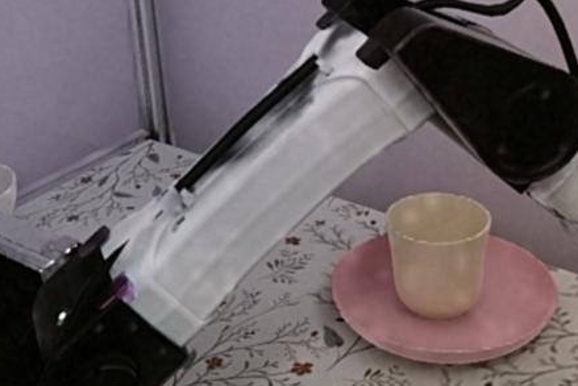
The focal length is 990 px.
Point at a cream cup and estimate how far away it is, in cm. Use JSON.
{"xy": [439, 282], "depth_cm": 84.8}
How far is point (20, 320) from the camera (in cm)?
65.6
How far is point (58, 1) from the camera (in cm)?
122.3
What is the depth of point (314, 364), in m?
0.84
